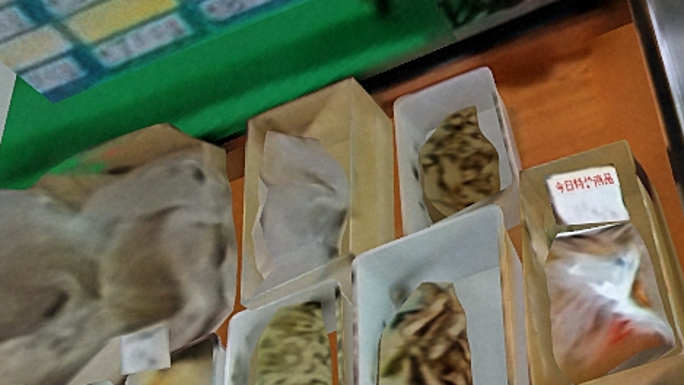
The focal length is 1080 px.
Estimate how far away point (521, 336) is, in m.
1.62
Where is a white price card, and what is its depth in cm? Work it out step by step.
Pixel: (570, 201)
Endpoints: (550, 203), (621, 191)
Size in the image = sqrt((621 - 550)^2 + (203 - 191)^2) = 72 px
Real size: about 10.5 cm
Depth = focal length * real size / size in the image = 1080 * 10.5 / 72 = 157.5 cm
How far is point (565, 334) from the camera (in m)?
1.49
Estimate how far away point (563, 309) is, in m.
1.49
